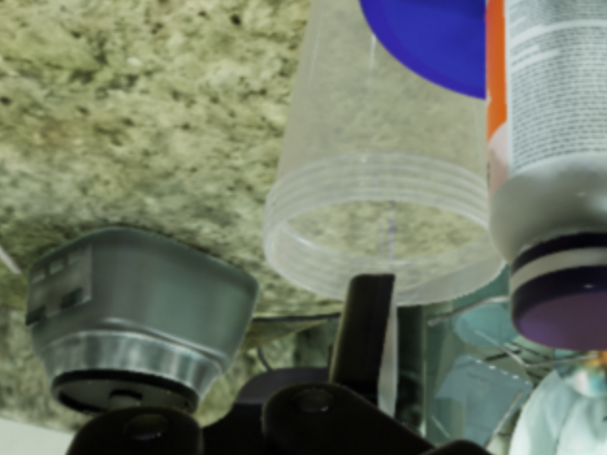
lens-to-bottle at [561, 70] distance - 0.23 m
point [147, 195] observed depth - 0.77 m
distant one of point [66, 41], point [41, 222] - point [41, 222]
sensor-to-point [180, 330] distance - 0.81 m
distance from camera to point [363, 446] - 0.11 m
range to point [299, 35] - 0.58 m
